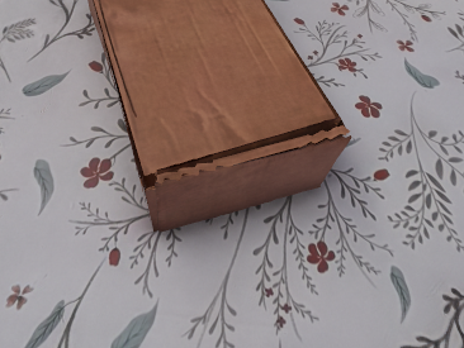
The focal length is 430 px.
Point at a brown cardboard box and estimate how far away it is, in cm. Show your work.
Pixel: (211, 62)
Edge pixels: (116, 86), (287, 37)
Span in the image = √((287 - 116)² + (86 - 37)²) = 178 px
Physical span ≈ 9.3 cm
Depth = focal length · physical span / span in the image = 430 · 9.3 / 178 = 22.5 cm
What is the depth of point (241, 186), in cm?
20.1
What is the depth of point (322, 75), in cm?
28.4
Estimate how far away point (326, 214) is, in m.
0.23
